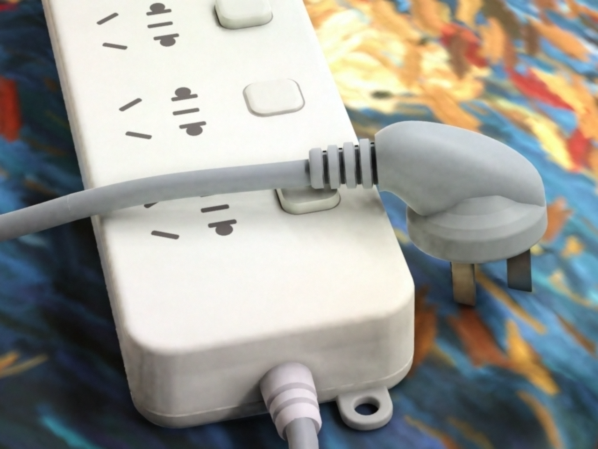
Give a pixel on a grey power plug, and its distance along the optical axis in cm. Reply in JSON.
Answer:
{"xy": [446, 185], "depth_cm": 52.2}

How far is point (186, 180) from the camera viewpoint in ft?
1.73

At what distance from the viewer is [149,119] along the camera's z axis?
1.853 ft

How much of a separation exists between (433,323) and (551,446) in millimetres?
53

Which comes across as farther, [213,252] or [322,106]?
[322,106]

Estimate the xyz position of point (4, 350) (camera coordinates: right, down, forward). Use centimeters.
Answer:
(-7.6, 3.2, 53.9)

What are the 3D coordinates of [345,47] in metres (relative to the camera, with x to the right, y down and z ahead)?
(0.014, -0.054, 0.636)

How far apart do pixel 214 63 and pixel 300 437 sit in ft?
0.44

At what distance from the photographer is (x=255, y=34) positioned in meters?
0.59

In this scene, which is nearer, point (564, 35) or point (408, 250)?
point (408, 250)

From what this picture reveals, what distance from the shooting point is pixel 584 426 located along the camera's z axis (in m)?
0.51

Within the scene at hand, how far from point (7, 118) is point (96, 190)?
9.3 centimetres

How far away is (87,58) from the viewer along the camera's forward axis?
58.7cm

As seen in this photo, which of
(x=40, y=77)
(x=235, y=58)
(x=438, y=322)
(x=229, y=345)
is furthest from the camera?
(x=40, y=77)

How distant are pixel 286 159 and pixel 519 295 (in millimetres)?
71

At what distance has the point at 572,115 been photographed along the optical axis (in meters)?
0.61

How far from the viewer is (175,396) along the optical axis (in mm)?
507

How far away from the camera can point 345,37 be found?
2.100 ft
